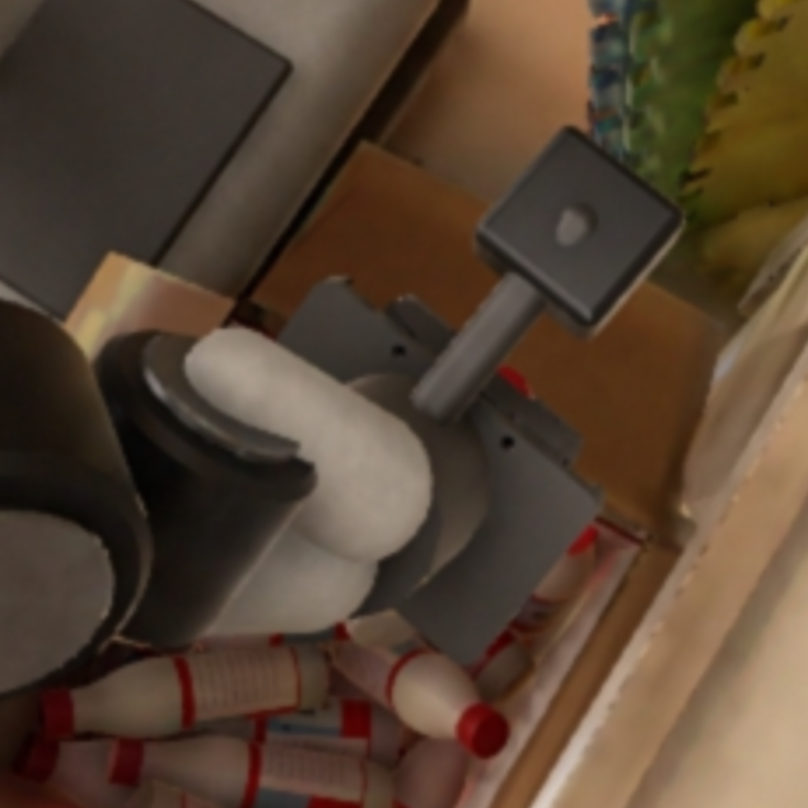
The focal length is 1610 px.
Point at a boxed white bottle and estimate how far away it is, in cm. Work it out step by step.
Position in the image: (295, 795)
Opposite edges: (143, 763), (391, 804)
Size in the image = sqrt((391 - 143)**2 + (804 - 763)**2) = 251 px
True size ~ 13.5 cm
Distance = focal length * true size / size in the image = 1610 * 13.5 / 251 = 86.6 cm
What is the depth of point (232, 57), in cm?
94.5
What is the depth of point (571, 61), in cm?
115.7
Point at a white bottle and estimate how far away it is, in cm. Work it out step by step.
Position in the image: (152, 694)
Opposite edges: (74, 709), (328, 672)
Size in the image = sqrt((328 - 74)**2 + (709 - 672)**2) = 257 px
True size ~ 13.6 cm
Distance = focal length * true size / size in the image = 1610 * 13.6 / 257 = 85.2 cm
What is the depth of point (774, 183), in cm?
106.9
